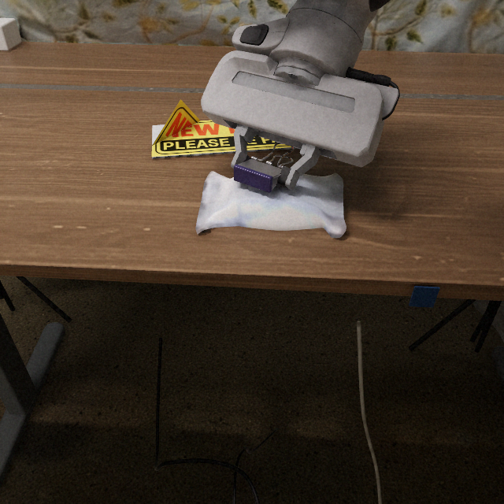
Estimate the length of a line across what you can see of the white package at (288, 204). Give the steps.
Real size ≈ 15.7 cm
Edge pixels: (200, 204), (343, 205)
Apparent size = √((343 - 200)² + (205 - 204)²) = 143 px
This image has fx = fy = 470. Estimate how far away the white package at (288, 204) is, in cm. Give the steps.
Depth = focal length · real size / apparent size = 470 · 15.7 / 143 = 51.6 cm
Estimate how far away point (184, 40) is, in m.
1.010
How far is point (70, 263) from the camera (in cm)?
44.4
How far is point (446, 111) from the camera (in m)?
0.744
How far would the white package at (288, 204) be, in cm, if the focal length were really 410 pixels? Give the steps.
Depth = focal length · real size / apparent size = 410 · 15.7 / 143 = 45.0 cm
